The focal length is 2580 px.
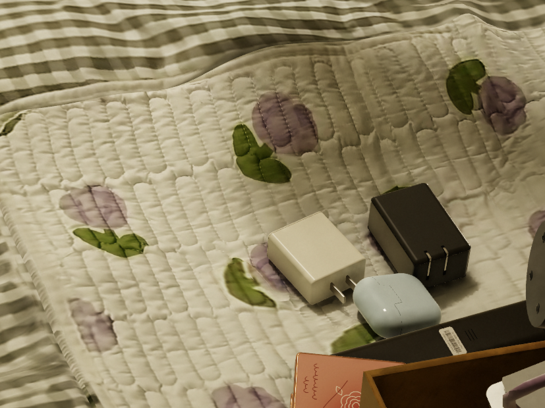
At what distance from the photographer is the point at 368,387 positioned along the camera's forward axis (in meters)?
1.459

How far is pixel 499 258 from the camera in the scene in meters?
1.734

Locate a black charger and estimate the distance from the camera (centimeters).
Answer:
[420, 231], 171.0 centimeters

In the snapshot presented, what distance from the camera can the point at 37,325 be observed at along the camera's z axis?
1.630 m

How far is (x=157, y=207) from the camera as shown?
1.739 m

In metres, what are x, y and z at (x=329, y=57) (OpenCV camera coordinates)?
(0.040, -0.104, 1.820)

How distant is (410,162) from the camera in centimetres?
179.2

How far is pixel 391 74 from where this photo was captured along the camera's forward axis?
1825 mm

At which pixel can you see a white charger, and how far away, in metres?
(302, 251), 1.702 metres

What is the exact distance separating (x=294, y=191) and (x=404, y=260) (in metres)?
0.103

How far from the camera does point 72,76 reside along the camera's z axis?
178.4cm

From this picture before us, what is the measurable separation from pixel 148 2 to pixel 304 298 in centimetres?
27.6

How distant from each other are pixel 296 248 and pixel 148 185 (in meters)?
0.118

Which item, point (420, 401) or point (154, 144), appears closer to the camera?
point (420, 401)

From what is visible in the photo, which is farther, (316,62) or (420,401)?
(316,62)

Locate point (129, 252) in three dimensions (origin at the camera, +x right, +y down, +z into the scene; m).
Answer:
(-0.094, 0.032, 1.692)

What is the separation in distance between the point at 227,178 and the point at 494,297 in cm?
20.4

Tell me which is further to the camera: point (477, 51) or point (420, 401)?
point (477, 51)

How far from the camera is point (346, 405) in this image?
158.3 cm
